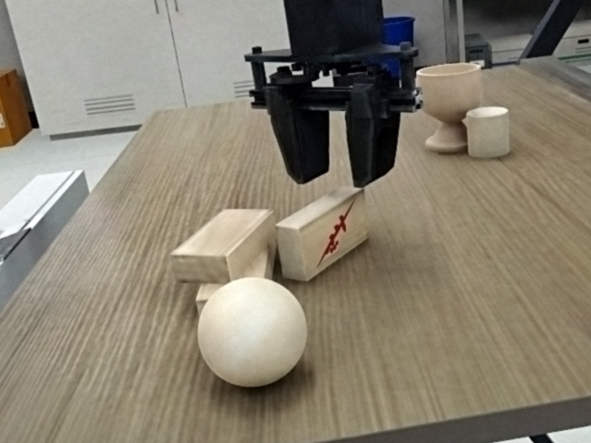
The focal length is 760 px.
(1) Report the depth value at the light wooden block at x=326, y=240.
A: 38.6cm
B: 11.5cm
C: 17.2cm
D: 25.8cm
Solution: A
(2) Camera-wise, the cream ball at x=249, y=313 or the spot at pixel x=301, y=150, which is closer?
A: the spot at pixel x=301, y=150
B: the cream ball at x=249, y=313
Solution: B
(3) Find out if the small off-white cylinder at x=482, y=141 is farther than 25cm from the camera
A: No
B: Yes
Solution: B
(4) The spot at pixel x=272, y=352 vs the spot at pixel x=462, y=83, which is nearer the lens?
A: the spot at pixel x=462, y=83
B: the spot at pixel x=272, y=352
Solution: B
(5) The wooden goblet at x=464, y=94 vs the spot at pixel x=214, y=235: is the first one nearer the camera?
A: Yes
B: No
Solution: B
